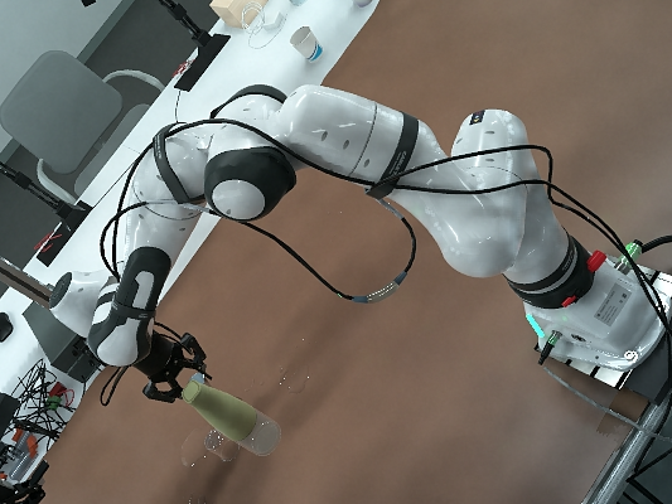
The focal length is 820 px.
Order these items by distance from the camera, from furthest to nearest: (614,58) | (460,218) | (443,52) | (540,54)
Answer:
(443,52), (540,54), (614,58), (460,218)

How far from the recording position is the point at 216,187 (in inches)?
40.55

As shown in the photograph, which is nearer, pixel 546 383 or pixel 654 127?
pixel 546 383

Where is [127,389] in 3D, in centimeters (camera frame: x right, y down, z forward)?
(-49.6, 32.9, 193.0)

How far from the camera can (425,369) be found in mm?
1476

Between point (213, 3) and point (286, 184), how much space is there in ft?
5.652

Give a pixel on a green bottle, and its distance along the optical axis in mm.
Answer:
[264,436], 1544 mm

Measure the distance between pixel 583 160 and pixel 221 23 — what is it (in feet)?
5.129

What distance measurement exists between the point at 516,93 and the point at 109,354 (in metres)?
0.997

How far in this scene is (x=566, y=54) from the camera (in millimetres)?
1703

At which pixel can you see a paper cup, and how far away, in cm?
[303,45], 219.3 cm

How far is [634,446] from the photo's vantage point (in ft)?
3.952

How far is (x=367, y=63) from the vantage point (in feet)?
6.860

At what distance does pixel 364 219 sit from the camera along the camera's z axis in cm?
178.1

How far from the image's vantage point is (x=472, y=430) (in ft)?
4.454

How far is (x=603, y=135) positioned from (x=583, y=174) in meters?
0.090

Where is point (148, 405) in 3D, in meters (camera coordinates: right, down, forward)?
(-0.431, 0.351, 1.860)

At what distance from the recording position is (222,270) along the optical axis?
197.2cm

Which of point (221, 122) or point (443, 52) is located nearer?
point (221, 122)

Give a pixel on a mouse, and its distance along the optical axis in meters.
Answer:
(0, 323), 2.403 meters
